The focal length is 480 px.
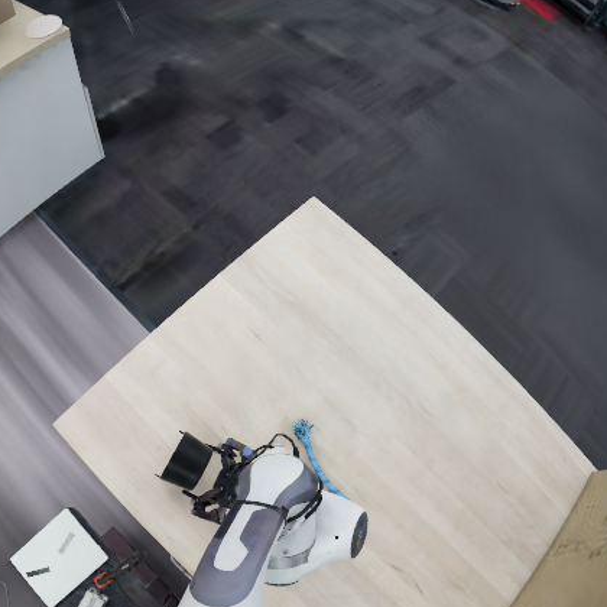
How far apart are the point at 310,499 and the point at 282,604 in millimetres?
431

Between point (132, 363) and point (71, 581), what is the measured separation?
0.518m

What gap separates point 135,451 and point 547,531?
3.132 ft

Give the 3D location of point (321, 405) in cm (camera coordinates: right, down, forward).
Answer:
(3.9, 21.0, 97.0)

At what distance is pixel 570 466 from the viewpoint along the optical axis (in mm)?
1014

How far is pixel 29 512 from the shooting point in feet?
4.793

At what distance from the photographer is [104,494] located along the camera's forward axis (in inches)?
61.06

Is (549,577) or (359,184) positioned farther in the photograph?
(359,184)

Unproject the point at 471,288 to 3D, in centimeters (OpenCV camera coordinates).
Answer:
(81.3, -8.6, 220.9)

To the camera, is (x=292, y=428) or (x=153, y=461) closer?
(x=153, y=461)

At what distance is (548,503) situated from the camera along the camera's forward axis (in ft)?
3.167

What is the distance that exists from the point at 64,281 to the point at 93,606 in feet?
4.761

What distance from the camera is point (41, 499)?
1492 millimetres

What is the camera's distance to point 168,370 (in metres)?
0.943

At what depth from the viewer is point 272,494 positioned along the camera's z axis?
0.503 meters

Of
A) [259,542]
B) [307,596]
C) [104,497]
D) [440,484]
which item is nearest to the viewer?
[259,542]

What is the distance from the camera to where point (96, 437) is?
0.859 metres

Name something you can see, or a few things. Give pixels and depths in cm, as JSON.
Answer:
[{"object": "white square slab", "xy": [57, 565], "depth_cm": 83.4}, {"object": "black bin", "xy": [182, 460], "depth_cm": 71.9}]
